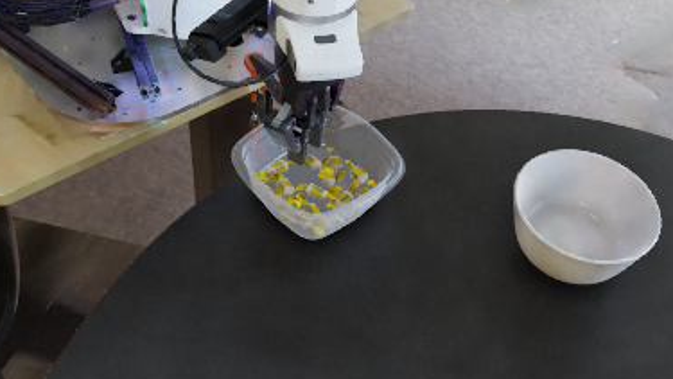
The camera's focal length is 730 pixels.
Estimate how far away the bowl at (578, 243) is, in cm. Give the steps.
True span ≈ 16.3 cm
Edge pixels: (515, 216), (659, 216)
Apparent span = 659 - 515 = 144 px
Distance from the camera = focal length · true span / apparent span = 730 · 16.3 / 144 = 82.6 cm
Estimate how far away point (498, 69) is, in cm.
225.8
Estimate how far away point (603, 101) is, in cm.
219.7
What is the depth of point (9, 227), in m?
1.121
